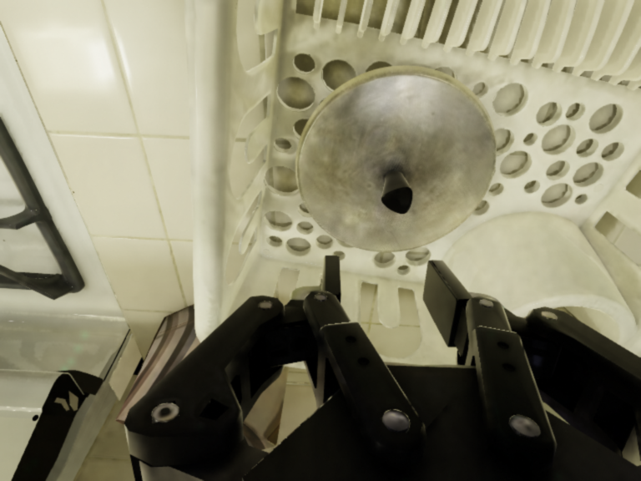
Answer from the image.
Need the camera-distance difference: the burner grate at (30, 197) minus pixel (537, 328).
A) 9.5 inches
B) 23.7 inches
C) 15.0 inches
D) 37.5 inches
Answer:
A) 9.5 inches
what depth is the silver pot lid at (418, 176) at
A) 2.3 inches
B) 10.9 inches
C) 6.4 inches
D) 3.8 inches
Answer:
B) 10.9 inches
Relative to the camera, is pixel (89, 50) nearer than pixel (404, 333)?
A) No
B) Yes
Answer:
B) Yes
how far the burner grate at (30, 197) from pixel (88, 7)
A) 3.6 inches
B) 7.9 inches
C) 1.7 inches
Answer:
B) 7.9 inches
